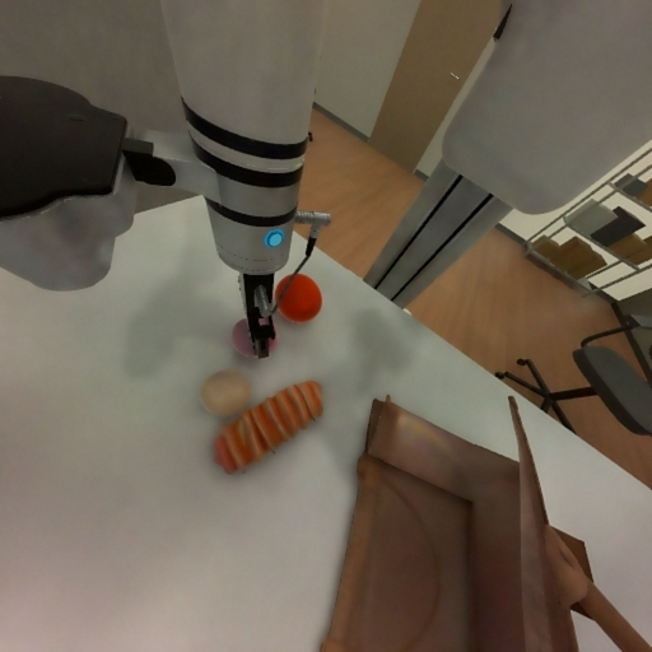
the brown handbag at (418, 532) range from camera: 0.258 metres
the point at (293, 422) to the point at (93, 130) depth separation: 0.165 metres
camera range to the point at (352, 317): 0.411 metres
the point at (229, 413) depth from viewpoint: 0.241 metres
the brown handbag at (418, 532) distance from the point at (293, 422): 0.222 metres
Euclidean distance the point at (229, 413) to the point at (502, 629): 0.402 metres
